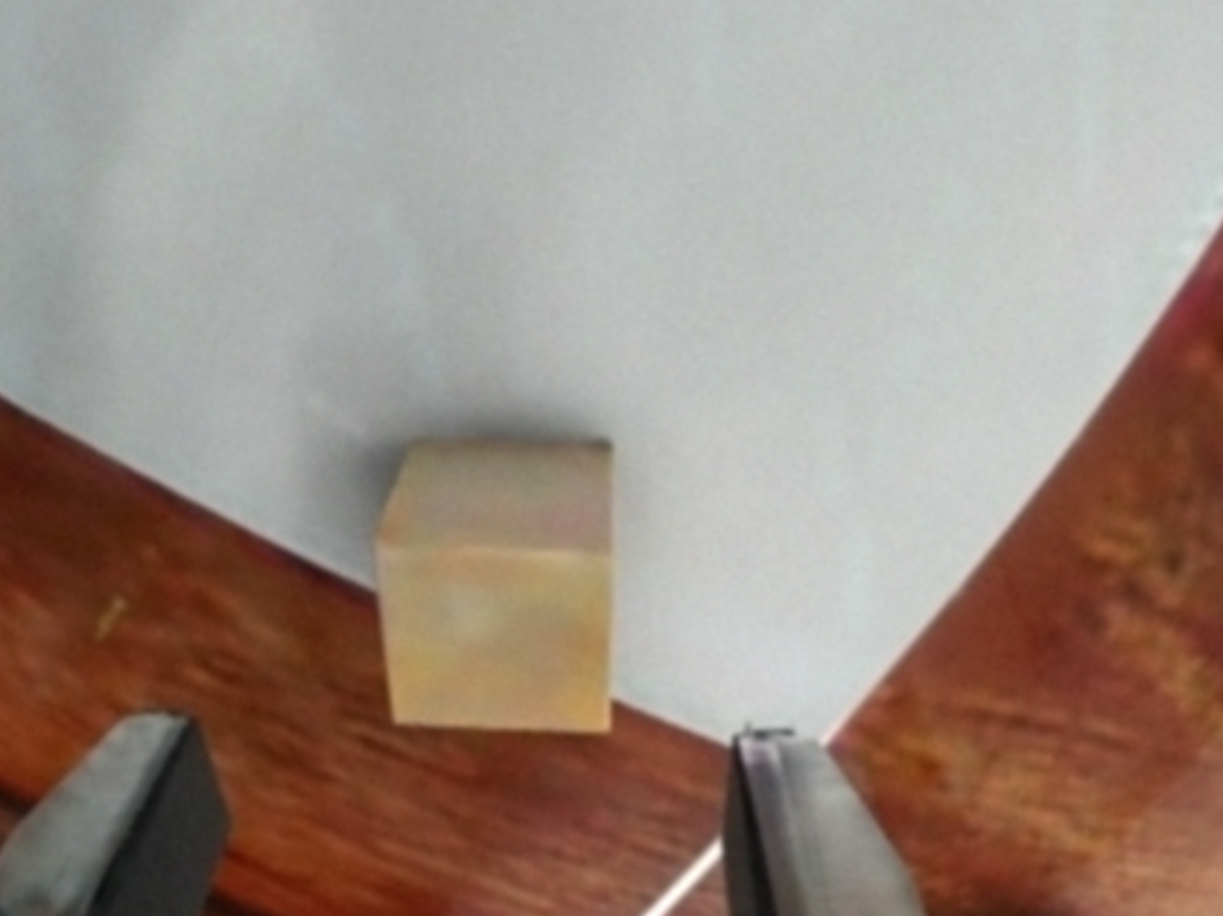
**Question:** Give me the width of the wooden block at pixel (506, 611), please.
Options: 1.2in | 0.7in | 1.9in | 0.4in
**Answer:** 1.2in

